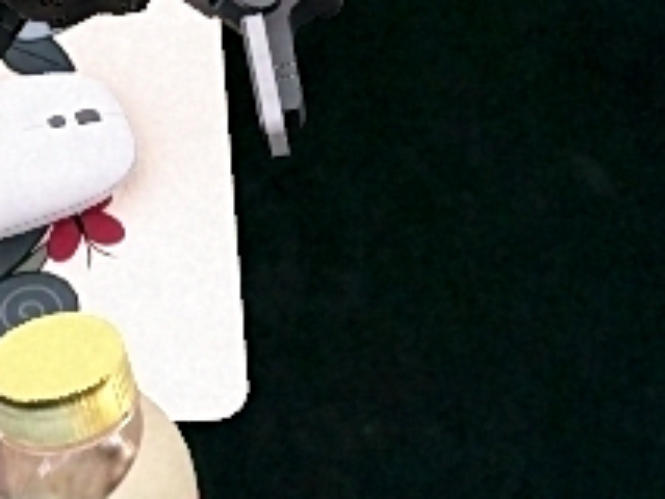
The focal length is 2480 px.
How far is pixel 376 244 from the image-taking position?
39.36 inches

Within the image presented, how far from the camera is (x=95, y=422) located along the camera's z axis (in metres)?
0.644

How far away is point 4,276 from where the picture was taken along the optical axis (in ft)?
3.206

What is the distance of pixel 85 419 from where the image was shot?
64.2 cm

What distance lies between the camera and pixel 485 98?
103.6cm

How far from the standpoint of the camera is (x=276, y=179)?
101.1 cm

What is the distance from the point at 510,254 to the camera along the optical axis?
1.002 m

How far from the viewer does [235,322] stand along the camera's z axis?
97.5 centimetres

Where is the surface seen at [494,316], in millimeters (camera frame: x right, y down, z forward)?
(65, 27, 989)

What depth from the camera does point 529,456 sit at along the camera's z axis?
961mm

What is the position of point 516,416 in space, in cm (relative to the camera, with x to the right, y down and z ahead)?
(7.2, 6.5, 96.9)

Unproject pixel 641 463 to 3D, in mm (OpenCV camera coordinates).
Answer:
(120, 83, 964)
